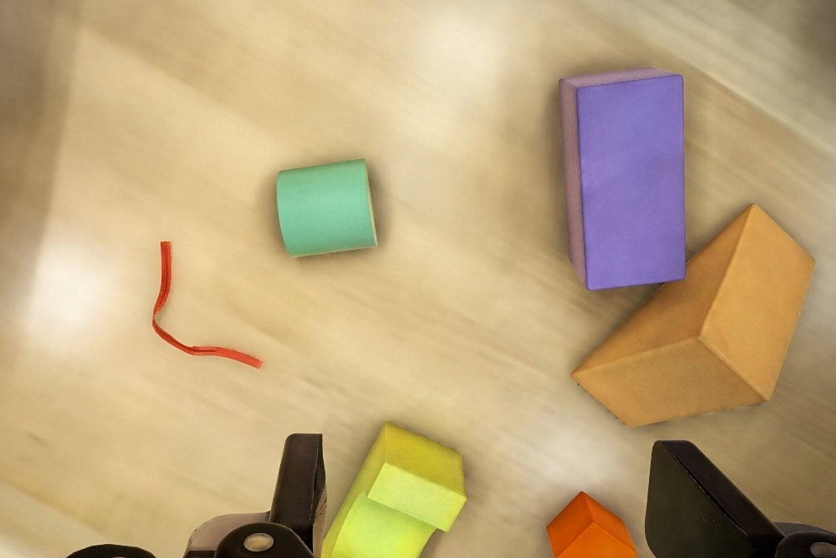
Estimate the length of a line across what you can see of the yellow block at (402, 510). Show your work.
Physical size ≈ 4.1 cm
Edge pixels: (352, 485), (436, 528)
Size in the image = √((436 - 352)² + (528 - 485)²) = 94 px
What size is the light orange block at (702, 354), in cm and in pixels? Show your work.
Physical size ≈ 10.1 cm
Edge pixels: (628, 426), (808, 254)
Size in the image = √((808 - 628)² + (426 - 254)²) = 249 px
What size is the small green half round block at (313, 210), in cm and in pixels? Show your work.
Physical size ≈ 3.7 cm
Edge pixels: (278, 215), (371, 202)
Size in the image = √((371 - 278)² + (215 - 202)²) = 94 px
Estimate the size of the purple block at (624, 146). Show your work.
Physical size ≈ 7.9 cm
Edge pixels: (620, 70), (632, 285)
Size in the image = √((632 - 620)² + (285 - 70)²) = 215 px
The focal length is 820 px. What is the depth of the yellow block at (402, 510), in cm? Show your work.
Distance from the camera = focal length × physical size / size in the image = 820 × 4.1 / 94 = 35.8 cm
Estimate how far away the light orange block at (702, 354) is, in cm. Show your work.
Distance from the camera = focal length × physical size / size in the image = 820 × 10.1 / 249 = 33.3 cm
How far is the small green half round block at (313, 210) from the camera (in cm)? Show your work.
Distance from the camera = focal length × physical size / size in the image = 820 × 3.7 / 94 = 32.3 cm
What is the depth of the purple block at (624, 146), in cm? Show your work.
Distance from the camera = focal length × physical size / size in the image = 820 × 7.9 / 215 = 30.1 cm
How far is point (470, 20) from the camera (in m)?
0.318
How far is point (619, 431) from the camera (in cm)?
36.3
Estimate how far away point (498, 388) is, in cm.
36.1
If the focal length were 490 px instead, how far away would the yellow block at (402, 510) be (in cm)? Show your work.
Distance from the camera = focal length × physical size / size in the image = 490 × 4.1 / 94 = 21.4 cm
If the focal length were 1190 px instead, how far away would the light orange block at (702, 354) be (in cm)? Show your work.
Distance from the camera = focal length × physical size / size in the image = 1190 × 10.1 / 249 = 48.3 cm
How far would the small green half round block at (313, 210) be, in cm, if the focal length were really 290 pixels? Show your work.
Distance from the camera = focal length × physical size / size in the image = 290 × 3.7 / 94 = 11.4 cm
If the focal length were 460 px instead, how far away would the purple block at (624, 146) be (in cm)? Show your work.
Distance from the camera = focal length × physical size / size in the image = 460 × 7.9 / 215 = 16.9 cm
